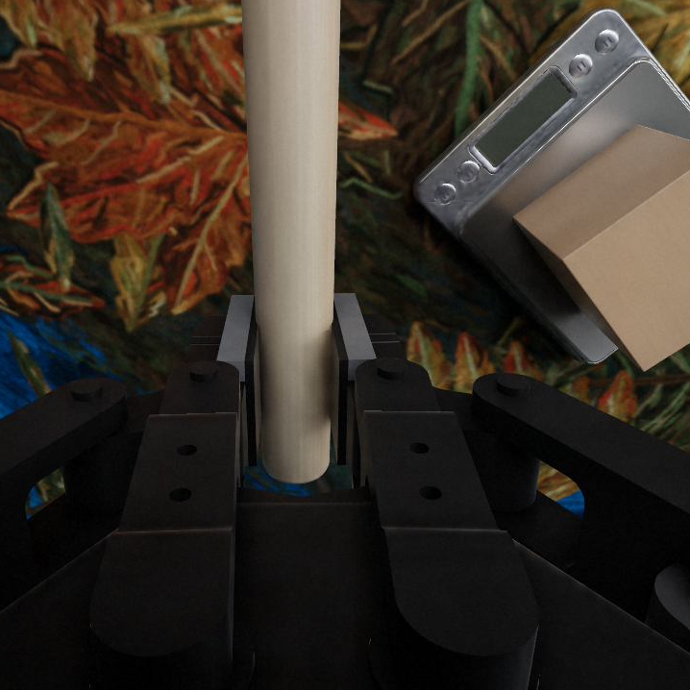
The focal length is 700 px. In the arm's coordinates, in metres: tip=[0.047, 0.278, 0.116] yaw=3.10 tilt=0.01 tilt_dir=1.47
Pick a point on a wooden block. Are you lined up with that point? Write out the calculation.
Wooden block: at (604, 237)
Where the gripper would land: (287, 177)
Gap right in the picture ≈ 0.111 m
Gap up in the picture ≈ -0.007 m
Picture right, in the arm's axes = (cos(yaw), sin(yaw)) = (cos(3.10), sin(3.10)) = (-0.999, 0.042)
Picture up, in the arm's axes = (-sin(yaw), cos(yaw)) = (-0.042, -0.999)
Move = gap right × picture right + gap up × picture up = 0.111 × (-0.999, 0.042) + (-0.007) × (-0.042, -0.999) = (-0.111, 0.012) m
New position = tip + move = (0.047, 0.278) + (-0.111, 0.012) = (-0.064, 0.290) m
Length of the move = √((-0.111)² + 0.012²) = 0.112 m
Lined up (within 0.02 m)? 0.112 ≥ 0.02, so no
